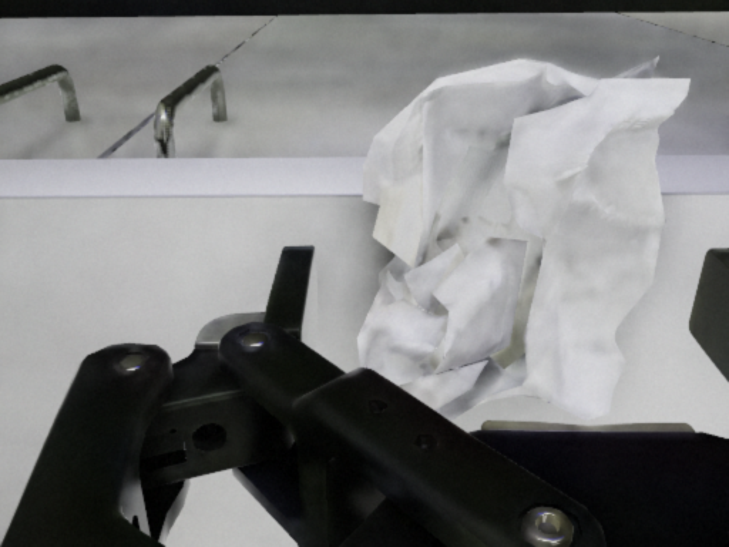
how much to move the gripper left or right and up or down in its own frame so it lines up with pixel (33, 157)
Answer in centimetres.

17.9 centimetres to the left, 2.1 centimetres down

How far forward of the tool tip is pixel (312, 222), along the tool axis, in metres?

0.025 metres

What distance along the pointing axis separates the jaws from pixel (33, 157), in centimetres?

14.6 centimetres

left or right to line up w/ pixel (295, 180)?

left

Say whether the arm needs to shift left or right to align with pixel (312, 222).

left

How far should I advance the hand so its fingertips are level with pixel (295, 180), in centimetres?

3.9 centimetres

